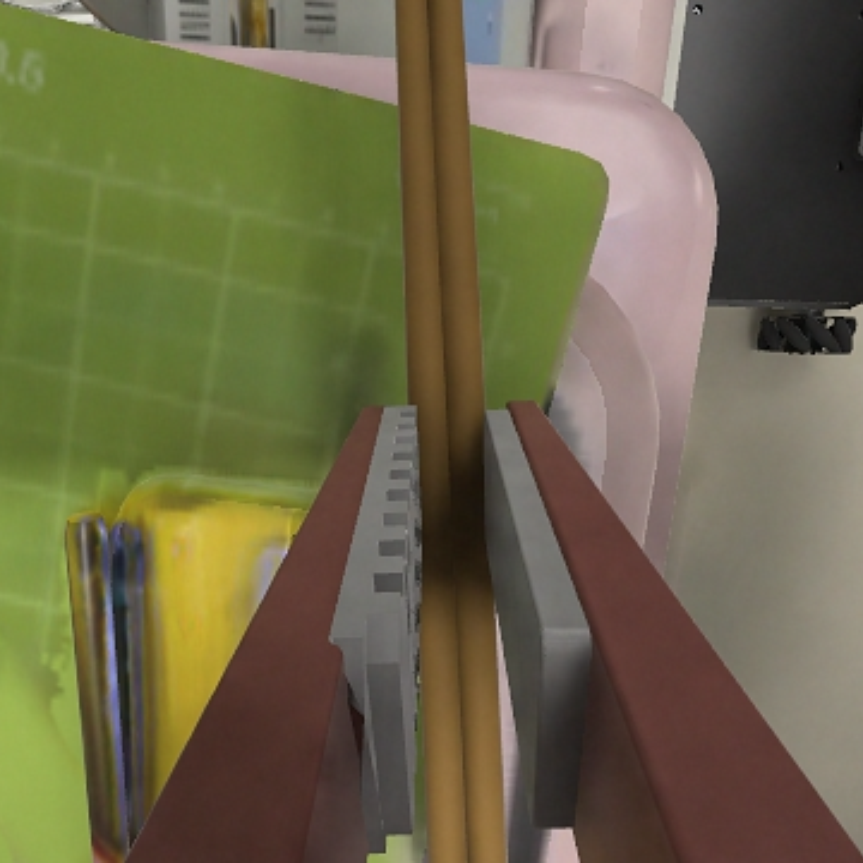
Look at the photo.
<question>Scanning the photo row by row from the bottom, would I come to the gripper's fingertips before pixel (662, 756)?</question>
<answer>No</answer>
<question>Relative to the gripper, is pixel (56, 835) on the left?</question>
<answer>Yes</answer>
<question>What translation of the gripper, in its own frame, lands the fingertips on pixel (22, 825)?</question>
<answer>Left 94 millimeters, then down 95 millimeters, then forward 14 millimeters</answer>
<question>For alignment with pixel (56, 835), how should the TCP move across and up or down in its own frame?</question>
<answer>Left 87 millimeters, then down 97 millimeters</answer>
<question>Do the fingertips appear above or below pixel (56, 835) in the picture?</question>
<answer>Above</answer>
